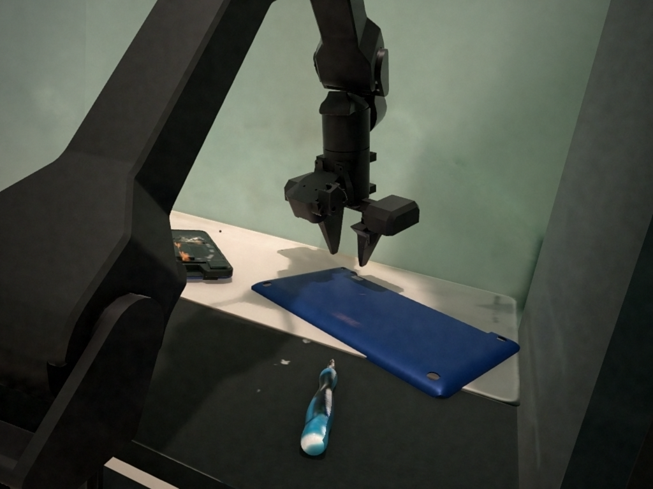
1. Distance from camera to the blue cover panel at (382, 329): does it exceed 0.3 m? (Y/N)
Y
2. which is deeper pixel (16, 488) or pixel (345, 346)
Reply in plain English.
Farther: pixel (345, 346)
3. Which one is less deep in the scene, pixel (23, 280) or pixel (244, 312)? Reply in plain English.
Pixel (23, 280) is the nearer one.
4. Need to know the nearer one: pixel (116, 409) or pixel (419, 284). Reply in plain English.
Pretty sure it's pixel (116, 409).
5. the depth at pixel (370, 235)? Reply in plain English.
Around 0.601 m.
